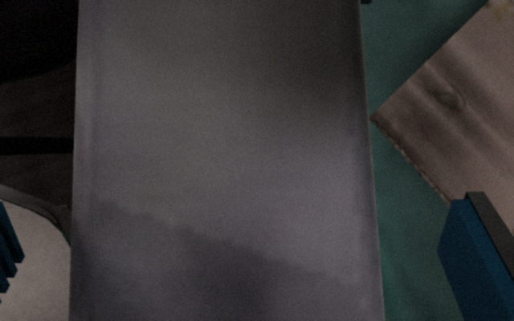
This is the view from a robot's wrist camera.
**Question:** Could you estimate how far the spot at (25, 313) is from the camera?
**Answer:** 16.7 inches

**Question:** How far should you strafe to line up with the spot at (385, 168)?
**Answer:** right 2.6 inches

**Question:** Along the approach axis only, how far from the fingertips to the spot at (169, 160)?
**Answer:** 0.5 inches

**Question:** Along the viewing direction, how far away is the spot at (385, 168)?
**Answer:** 8.8 inches

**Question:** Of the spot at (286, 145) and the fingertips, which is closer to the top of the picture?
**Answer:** the spot at (286, 145)

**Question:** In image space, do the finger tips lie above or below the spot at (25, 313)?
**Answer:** above

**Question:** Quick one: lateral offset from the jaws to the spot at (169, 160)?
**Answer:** left 0.5 inches

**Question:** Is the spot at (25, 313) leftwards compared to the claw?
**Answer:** yes

